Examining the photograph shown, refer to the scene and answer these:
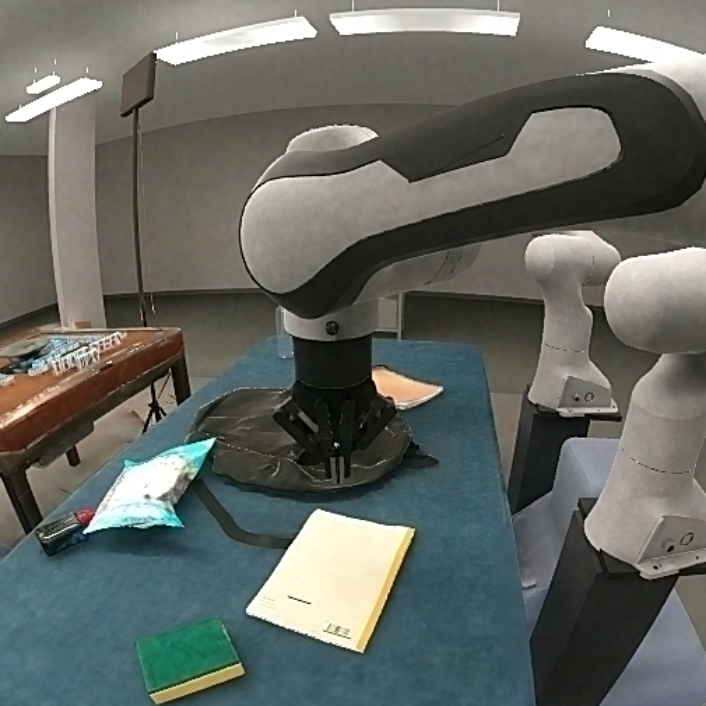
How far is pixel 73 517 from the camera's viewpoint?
529 mm

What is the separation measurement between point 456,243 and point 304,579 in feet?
1.449

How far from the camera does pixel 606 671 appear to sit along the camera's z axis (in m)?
0.515

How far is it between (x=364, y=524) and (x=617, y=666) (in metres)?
0.504

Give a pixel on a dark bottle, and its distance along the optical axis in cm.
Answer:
(60, 531), 49.8 cm

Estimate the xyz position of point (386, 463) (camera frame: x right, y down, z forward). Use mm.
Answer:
(52, 174, 687)

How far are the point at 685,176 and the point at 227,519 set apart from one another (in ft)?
2.091

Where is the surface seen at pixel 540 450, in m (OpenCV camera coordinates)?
(0.434, 0.222, 0.950)

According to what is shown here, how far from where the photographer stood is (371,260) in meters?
0.211

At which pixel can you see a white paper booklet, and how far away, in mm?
(355, 565), 501 mm

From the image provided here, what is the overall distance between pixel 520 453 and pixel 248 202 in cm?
97.2

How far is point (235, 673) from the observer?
0.343 meters

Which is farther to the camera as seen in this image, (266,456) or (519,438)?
(519,438)

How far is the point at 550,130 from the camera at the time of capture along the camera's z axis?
0.472 feet

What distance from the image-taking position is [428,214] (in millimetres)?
184

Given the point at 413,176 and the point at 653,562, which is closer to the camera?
the point at 413,176

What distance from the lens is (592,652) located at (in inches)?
19.85

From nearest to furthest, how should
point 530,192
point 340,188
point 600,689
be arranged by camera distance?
point 530,192 → point 340,188 → point 600,689

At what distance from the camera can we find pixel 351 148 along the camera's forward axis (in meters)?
0.202
